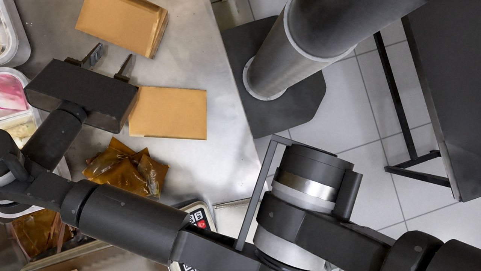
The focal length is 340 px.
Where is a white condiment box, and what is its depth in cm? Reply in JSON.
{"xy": [17, 42], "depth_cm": 58.1}
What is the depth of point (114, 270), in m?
0.564
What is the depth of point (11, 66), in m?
0.632
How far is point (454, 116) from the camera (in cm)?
107.5
